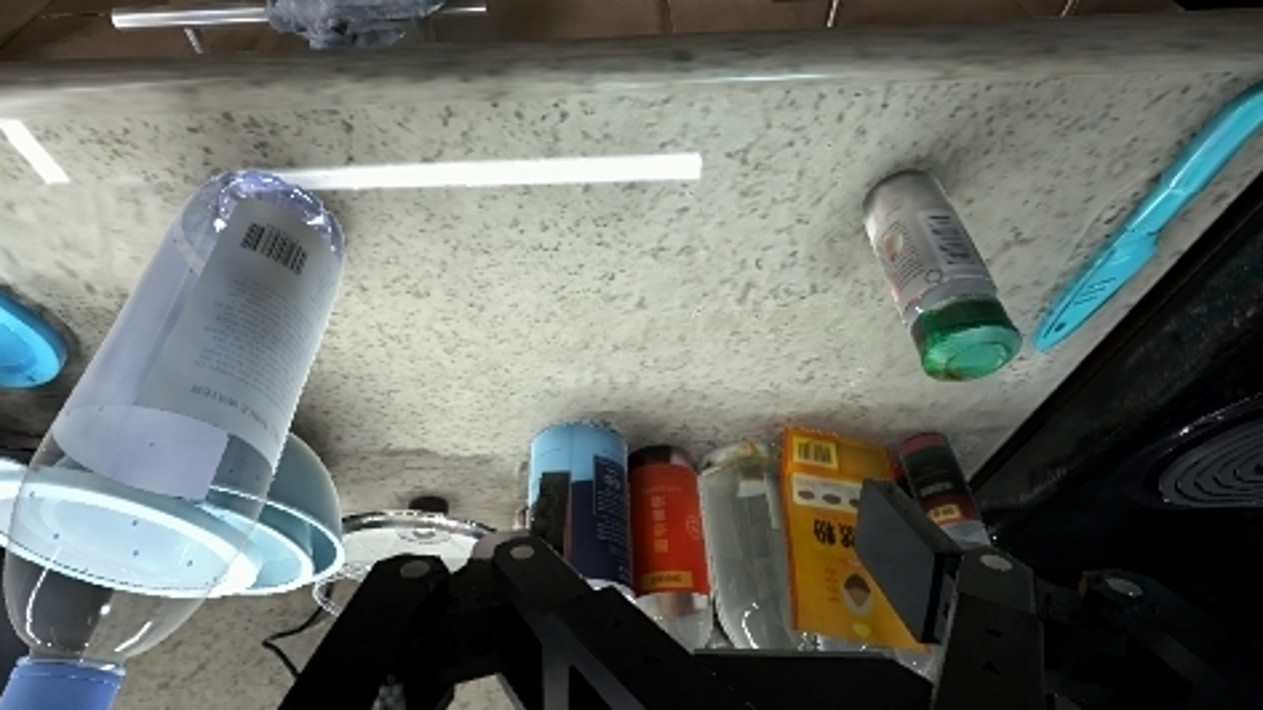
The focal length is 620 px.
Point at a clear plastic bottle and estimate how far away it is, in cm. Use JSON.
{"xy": [161, 396], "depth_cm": 23.4}
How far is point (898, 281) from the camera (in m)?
0.301
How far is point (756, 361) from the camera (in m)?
0.461
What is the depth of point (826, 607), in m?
0.466
